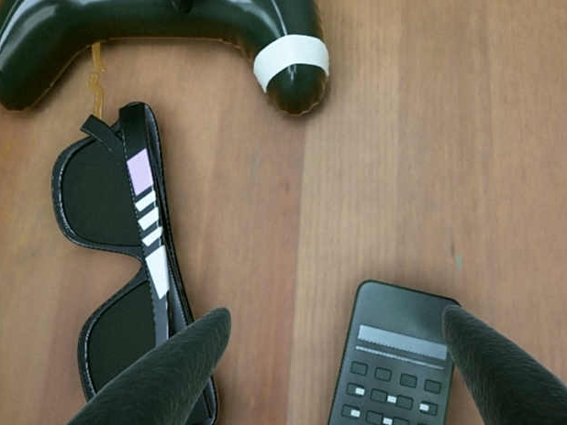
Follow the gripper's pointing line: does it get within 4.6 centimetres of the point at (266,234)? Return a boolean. true
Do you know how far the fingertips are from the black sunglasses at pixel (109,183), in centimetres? The fingertips are 13.1 centimetres from the black sunglasses at pixel (109,183).
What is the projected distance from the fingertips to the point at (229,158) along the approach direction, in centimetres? 8.2 centimetres or so.
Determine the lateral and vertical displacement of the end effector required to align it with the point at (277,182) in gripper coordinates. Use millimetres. To line the gripper up with the point at (277,182) in its own frame, it should move 27 millimetres left and 36 millimetres up.
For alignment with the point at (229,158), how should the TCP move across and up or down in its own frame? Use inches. Aligning the claw with the point at (229,158) in the gripper's frame takes 2.0 inches left and 1.9 inches up.
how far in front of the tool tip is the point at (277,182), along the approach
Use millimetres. About 78 millimetres, forward only.
